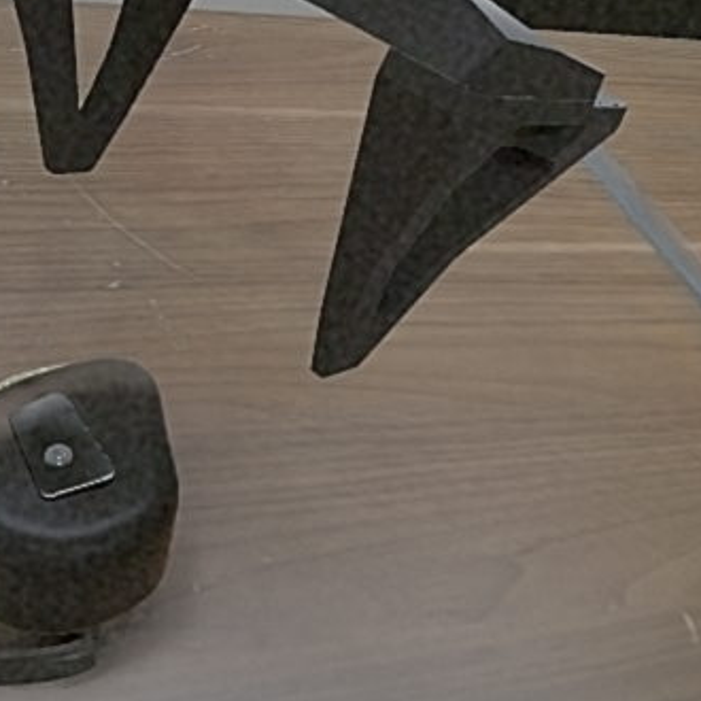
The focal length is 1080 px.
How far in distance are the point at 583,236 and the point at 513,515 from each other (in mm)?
174

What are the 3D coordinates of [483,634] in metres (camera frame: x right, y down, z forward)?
(0.036, 0.077, 0.307)

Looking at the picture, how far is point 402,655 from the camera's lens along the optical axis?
0.296 metres

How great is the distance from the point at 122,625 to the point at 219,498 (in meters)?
0.051

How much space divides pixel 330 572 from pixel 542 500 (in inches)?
3.10

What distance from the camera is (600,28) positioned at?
1569 millimetres

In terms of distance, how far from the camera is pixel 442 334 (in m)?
0.402

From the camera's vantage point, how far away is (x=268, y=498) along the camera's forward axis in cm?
32.5

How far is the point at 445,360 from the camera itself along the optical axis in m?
0.391

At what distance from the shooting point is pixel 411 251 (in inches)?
8.92

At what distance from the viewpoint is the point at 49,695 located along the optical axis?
0.866 feet

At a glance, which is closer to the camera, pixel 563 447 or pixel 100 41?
pixel 563 447

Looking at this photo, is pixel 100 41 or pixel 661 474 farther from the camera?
pixel 100 41

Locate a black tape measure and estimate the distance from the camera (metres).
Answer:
(64,468), 0.266 metres

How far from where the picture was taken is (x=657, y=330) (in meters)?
0.434

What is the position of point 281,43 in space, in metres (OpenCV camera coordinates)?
(-0.037, -0.163, 0.559)

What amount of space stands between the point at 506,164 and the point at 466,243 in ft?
0.060
